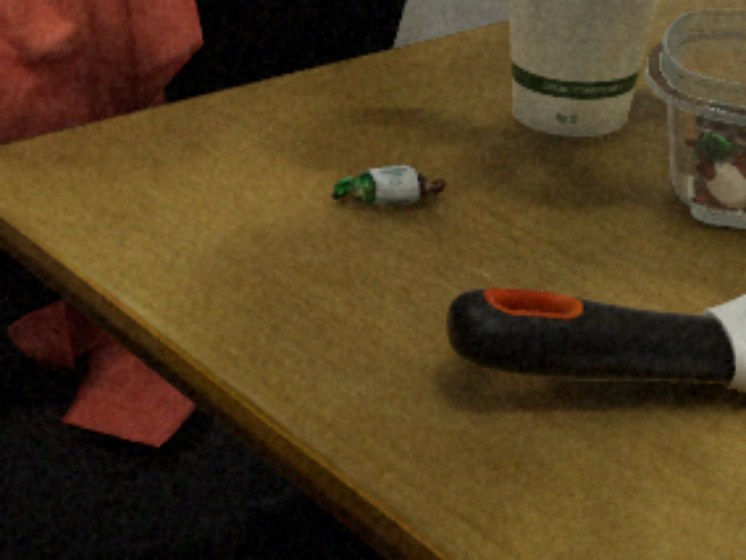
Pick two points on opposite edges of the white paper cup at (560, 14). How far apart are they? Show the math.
Actual size ≈ 7.2 cm
Edges: (509, 14), (654, 14)
Apparent size = 654 − 509 = 145 px
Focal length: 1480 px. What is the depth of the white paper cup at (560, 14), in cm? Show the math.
Distance from the camera = focal length × actual size ÷ apparent size = 1480 × 7.2 ÷ 145 = 73.5 cm
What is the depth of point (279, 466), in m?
0.543
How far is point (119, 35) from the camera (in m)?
0.984
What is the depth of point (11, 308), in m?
1.118
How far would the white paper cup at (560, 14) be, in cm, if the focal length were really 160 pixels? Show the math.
Distance from the camera = focal length × actual size ÷ apparent size = 160 × 7.2 ÷ 145 = 7.9 cm
